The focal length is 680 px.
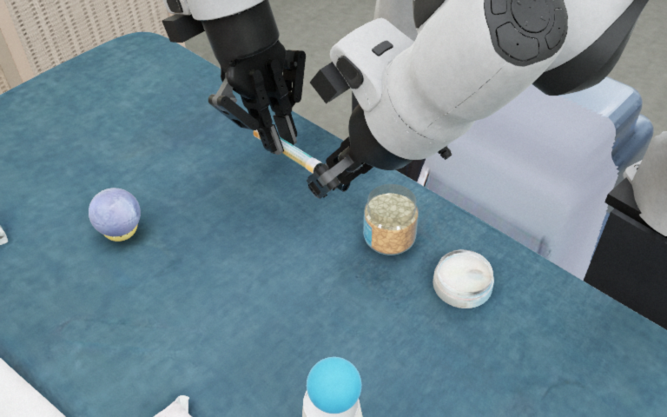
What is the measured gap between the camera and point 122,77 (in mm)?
1146

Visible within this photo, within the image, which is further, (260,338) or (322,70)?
(260,338)

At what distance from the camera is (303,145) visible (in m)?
1.016

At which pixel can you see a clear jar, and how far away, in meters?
(383,213), 0.843 meters

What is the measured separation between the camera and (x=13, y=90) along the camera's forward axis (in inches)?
44.32

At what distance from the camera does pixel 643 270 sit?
36.35 inches

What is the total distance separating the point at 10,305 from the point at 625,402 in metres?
0.712

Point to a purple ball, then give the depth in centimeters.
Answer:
(106, 210), 83.9 centimeters

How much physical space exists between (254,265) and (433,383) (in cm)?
26.8

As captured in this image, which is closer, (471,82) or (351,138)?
(471,82)

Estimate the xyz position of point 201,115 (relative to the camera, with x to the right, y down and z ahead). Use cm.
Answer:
(-20.7, -14.6, 107.0)

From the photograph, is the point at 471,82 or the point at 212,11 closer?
the point at 471,82

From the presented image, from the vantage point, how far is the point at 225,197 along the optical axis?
0.942m

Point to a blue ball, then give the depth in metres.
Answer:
(340, 387), 0.597 metres

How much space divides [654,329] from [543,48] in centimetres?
45.8

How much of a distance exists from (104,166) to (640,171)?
748 millimetres

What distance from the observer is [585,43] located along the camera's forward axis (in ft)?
1.803

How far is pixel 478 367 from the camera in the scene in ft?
2.463

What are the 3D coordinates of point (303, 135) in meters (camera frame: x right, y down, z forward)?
(-0.046, -0.110, 1.032)

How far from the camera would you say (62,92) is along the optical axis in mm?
1120
